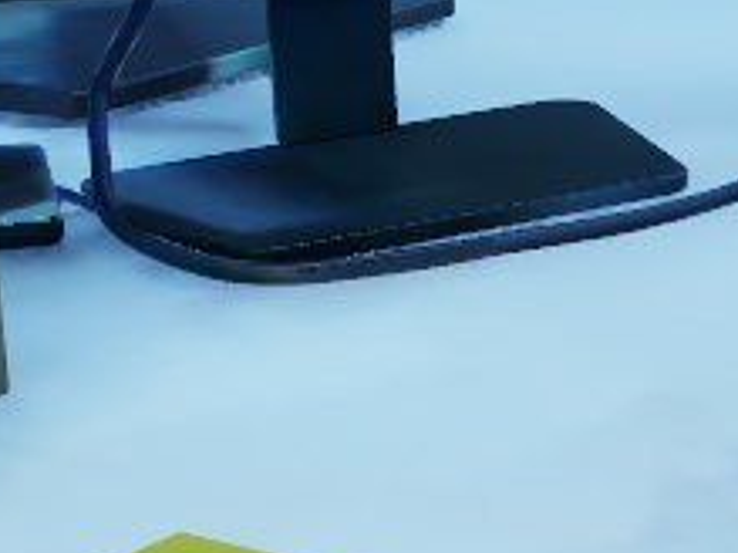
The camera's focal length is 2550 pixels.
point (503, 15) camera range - 1541 millimetres
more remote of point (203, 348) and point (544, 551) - Point (203, 348)
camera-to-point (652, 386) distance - 823 millimetres
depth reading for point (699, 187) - 1089 millimetres
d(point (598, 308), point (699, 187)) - 191 millimetres
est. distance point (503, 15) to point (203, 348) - 692 millimetres
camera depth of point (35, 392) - 848 millimetres
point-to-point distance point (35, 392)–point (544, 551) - 228 millimetres
